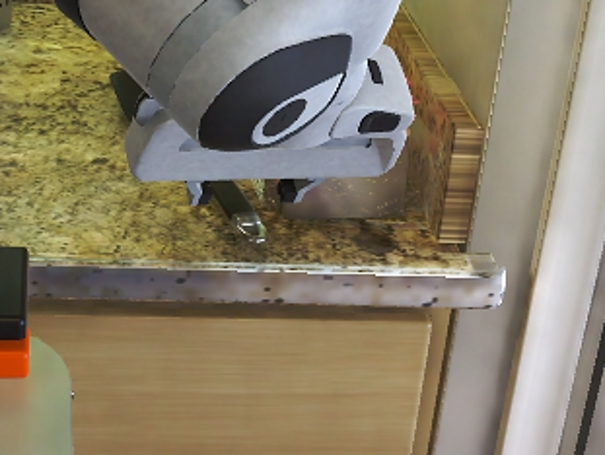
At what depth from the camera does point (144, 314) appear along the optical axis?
39.87 inches

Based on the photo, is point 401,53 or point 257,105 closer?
point 257,105

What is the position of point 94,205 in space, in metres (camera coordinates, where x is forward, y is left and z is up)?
(1.042, 0.171, 0.018)

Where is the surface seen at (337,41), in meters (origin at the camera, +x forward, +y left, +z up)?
(0.749, -0.021, 0.109)

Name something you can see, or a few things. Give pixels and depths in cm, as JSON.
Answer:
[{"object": "wide drawer", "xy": [133, 407], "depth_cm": 104.6}]

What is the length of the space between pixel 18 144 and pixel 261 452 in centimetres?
34.8

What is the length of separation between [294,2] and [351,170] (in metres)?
0.245

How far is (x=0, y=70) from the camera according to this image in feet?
4.256

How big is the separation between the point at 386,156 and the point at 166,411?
0.949 feet

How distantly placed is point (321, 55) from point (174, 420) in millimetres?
427

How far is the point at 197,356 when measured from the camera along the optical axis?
40.60 inches

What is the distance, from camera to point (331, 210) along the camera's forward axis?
3.470 feet

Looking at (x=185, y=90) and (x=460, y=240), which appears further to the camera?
(x=460, y=240)

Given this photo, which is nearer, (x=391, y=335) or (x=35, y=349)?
(x=35, y=349)

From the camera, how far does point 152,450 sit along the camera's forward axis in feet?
3.503

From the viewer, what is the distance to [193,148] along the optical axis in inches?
34.92

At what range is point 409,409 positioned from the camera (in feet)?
3.544

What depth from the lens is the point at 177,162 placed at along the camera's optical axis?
893 mm
